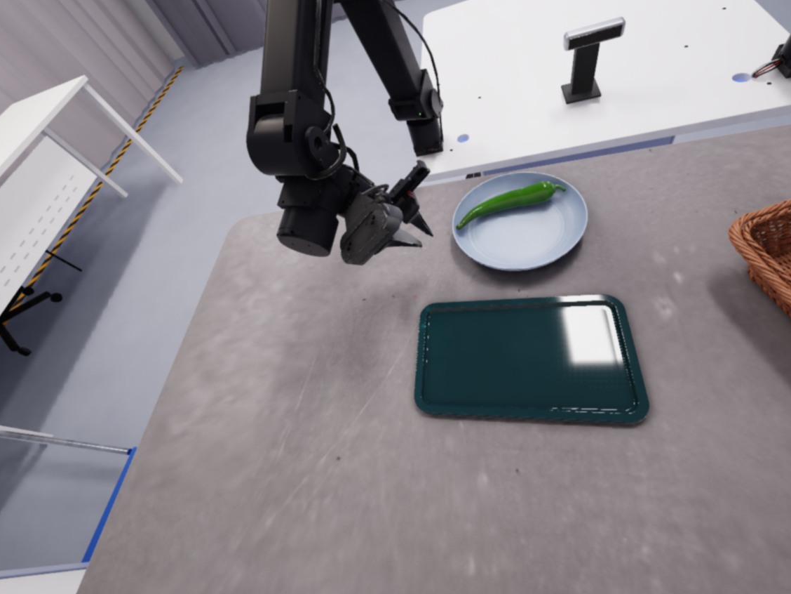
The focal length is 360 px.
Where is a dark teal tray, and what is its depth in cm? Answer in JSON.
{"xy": [521, 379], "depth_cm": 45.1}
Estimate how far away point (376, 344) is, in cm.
54.4
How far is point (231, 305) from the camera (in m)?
0.685
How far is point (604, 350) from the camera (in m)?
0.439
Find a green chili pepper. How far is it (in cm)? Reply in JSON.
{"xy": [548, 190], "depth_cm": 55.4}
